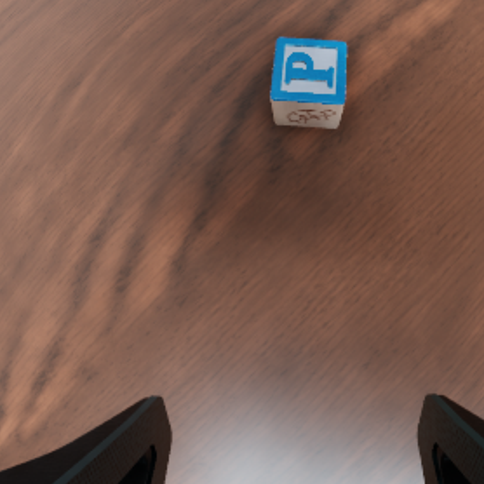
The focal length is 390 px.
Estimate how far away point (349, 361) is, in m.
0.165
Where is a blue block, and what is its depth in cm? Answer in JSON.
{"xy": [303, 61], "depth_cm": 15.8}
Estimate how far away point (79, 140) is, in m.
0.188
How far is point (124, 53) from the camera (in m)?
0.196
